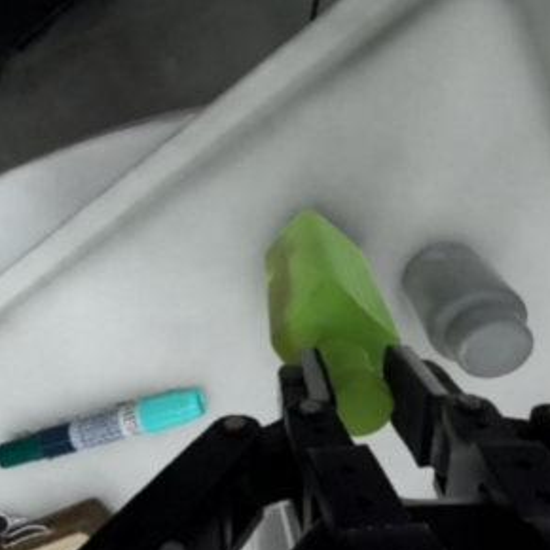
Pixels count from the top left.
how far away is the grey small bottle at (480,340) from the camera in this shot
20.8 cm, roughly.
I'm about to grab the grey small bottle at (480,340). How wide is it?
I'd say 4.2 cm.
